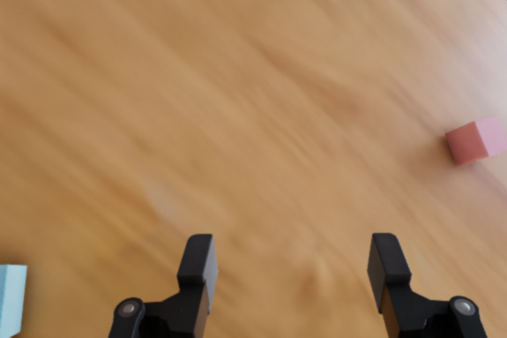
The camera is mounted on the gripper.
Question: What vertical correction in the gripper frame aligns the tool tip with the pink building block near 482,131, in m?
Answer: 0.034 m down

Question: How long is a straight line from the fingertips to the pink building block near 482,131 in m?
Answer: about 0.231 m

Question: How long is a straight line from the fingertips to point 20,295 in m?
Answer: about 0.136 m

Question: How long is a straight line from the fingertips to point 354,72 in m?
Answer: about 0.206 m

